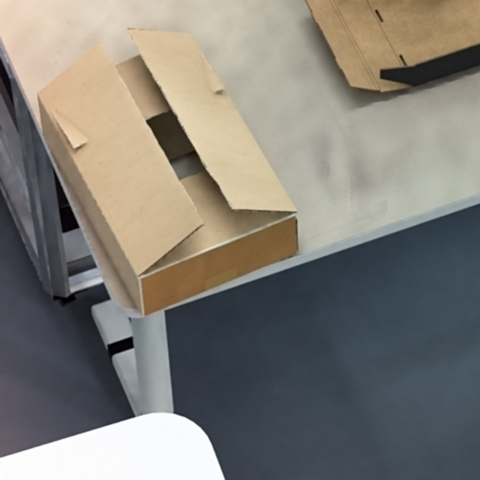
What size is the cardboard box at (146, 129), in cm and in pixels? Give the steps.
Physical size ~ 38.6 cm
Opposite edges: (99, 42), (229, 281)
Size in the image = sqrt((229 - 99)**2 + (281 - 42)**2) = 272 px
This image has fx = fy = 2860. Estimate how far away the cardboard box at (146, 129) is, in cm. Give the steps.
Distance from the camera = focal length * physical size / size in the image = 2860 * 38.6 / 272 = 405.9 cm
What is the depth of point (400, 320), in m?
5.05
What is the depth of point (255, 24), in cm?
426.5
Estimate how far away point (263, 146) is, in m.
4.14
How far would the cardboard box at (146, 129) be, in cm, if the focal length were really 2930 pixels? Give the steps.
Distance from the camera = focal length * physical size / size in the image = 2930 * 38.6 / 272 = 415.8 cm
